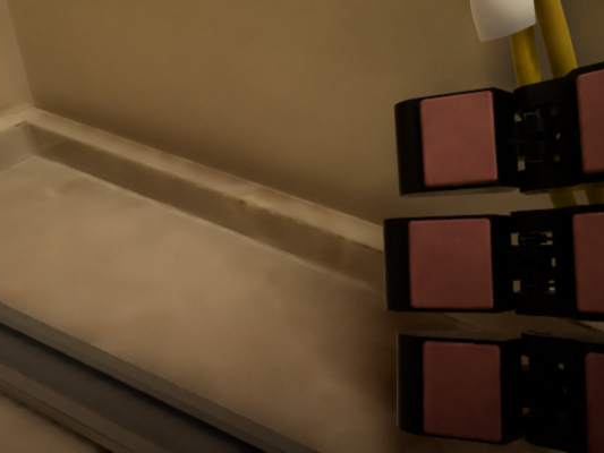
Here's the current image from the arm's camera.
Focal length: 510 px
How far off is the point at (287, 284) from whoever took this picture (inches)? Just the number. 8.4
In this picture, how far from the camera is the point at (399, 219) (inches)? Just the number. 5.6
In this photo, does the point at (193, 367) lie less than 5 in from the point the shot was taken from? No.
